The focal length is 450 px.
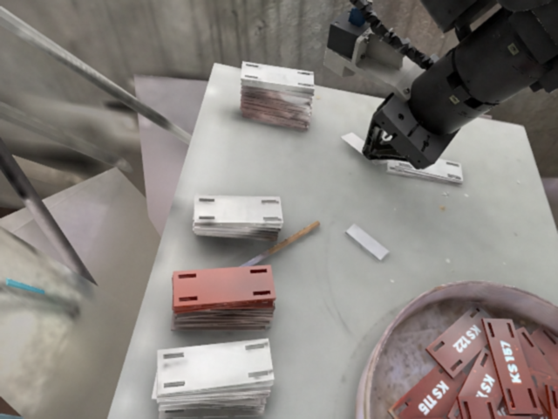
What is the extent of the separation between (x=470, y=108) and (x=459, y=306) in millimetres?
170

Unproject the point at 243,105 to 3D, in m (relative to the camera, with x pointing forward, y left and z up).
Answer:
(0.476, 0.038, 0.111)

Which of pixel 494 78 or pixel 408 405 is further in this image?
pixel 408 405

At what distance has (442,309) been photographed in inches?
15.21

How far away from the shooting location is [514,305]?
38.9cm

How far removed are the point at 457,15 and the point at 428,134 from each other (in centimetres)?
10.1

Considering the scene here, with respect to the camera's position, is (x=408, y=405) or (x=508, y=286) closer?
(x=408, y=405)

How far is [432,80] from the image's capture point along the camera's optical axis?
354mm

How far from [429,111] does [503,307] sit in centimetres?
18.6

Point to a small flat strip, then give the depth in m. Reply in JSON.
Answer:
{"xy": [357, 144], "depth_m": 0.484}

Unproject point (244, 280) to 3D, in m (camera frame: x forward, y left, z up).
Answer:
(0.334, 0.026, -0.053)

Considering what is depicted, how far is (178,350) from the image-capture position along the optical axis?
294mm

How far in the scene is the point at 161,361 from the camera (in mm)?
288

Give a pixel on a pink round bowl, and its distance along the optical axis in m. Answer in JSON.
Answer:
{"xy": [423, 319], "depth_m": 0.378}

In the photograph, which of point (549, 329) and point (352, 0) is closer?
point (352, 0)

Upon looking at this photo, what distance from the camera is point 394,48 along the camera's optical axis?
0.370 metres

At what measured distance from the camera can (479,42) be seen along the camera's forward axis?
0.312 meters

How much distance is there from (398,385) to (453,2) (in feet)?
0.920

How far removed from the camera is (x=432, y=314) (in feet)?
1.253
